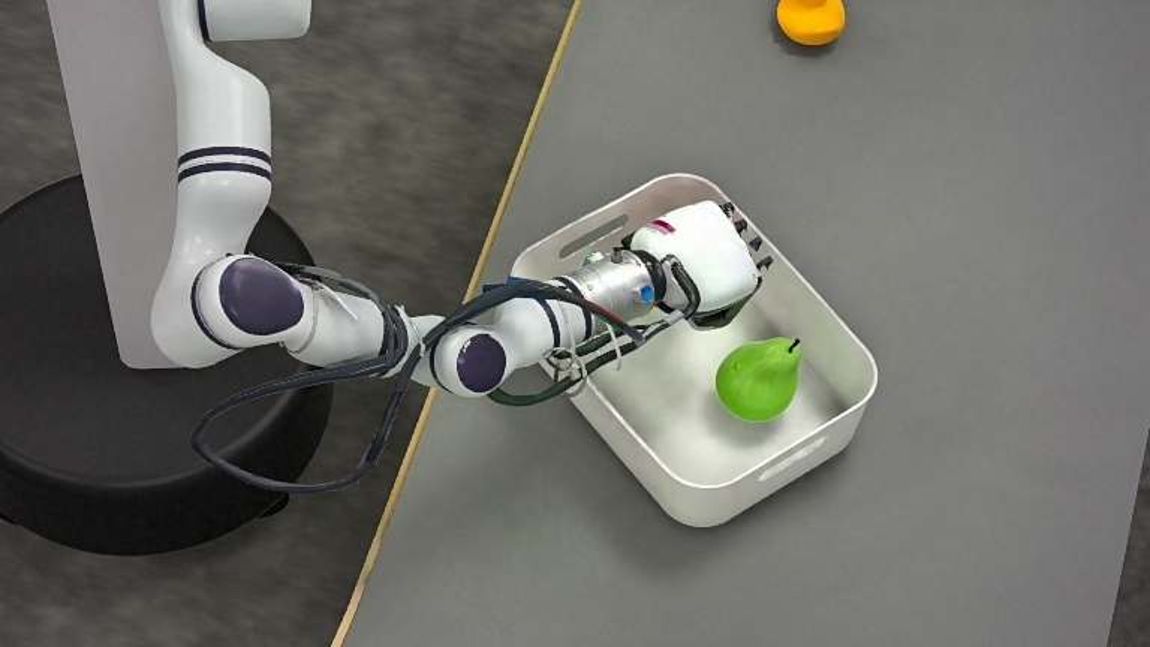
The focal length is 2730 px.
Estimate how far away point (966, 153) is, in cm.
256.0
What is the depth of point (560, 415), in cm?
239.3
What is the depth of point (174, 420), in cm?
301.9
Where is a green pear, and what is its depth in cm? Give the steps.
Location: (749, 393)
Opposite edges: (715, 379), (798, 379)
Apparent size = 798 - 715 = 83 px
True size: about 7.3 cm
Depth = focal length * true size / apparent size = 2730 * 7.3 / 83 = 240.1 cm
